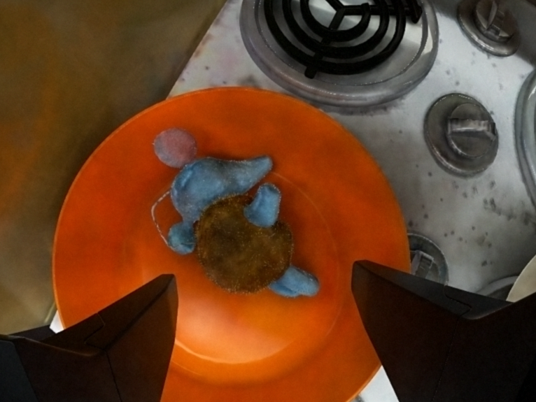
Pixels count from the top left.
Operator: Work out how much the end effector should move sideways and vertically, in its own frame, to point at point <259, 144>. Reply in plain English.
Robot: The alignment correction needed for point <259, 144> in gripper coordinates is 0.4cm right and 3.4cm up.
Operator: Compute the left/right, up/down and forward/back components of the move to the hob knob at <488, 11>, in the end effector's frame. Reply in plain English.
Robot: Measured from the fingertips in the gripper's frame, the hob knob at <488, 11> lies 16.9cm right, 13.1cm up and 10.6cm forward.
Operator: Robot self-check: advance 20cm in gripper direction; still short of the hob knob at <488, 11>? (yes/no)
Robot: no
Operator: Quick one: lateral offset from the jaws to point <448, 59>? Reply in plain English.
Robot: Taken left-right from the claw, point <448, 59> is located 13.3cm right.
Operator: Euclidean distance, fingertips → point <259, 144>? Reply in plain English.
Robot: From the fingertips, the distance to point <259, 144> comes to 8.8cm.
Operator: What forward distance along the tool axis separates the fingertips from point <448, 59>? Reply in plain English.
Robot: Along the gripper's pointing direction, point <448, 59> lies ahead of the fingertips by 11.0cm.
